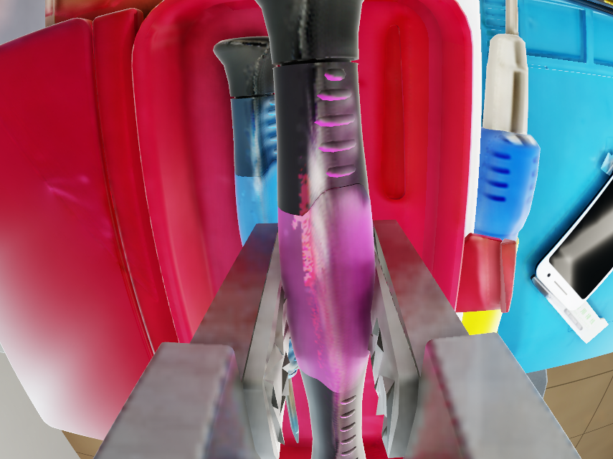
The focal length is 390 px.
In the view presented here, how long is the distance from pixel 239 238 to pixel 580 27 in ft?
0.68

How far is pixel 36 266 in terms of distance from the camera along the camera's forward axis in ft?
0.36

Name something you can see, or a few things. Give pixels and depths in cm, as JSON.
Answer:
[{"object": "magenta screwdriver", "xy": [328, 253], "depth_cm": 4.8}]

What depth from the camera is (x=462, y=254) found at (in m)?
0.10

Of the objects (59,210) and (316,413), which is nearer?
(316,413)

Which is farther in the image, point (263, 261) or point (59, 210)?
point (59, 210)

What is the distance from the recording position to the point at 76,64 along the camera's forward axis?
0.08 metres

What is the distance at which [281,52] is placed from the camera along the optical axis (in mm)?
41

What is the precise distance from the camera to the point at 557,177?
7.30 inches

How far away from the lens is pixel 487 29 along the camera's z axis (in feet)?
0.51

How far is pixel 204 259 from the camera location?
0.11 metres

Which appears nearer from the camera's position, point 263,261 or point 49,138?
point 263,261

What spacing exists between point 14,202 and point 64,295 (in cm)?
3.5

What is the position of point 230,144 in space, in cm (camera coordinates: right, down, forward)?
(-2.0, -2.2, 9.8)

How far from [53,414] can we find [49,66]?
0.15 metres

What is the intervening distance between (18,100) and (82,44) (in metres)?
0.03

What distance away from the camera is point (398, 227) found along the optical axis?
0.07 metres

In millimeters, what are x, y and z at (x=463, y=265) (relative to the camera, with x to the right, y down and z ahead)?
(46, 11, 106)
